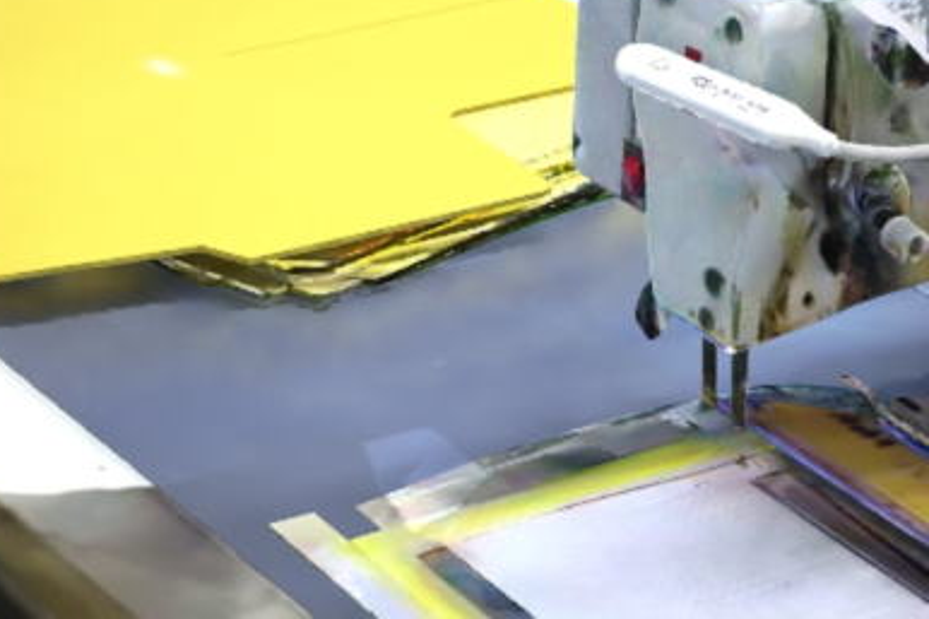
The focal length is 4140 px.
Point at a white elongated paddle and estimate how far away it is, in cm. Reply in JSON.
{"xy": [807, 138], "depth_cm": 200.8}
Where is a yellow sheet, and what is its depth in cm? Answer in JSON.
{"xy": [191, 63], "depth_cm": 264.4}
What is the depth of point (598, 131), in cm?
218.6
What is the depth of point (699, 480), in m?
2.189
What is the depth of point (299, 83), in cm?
261.5
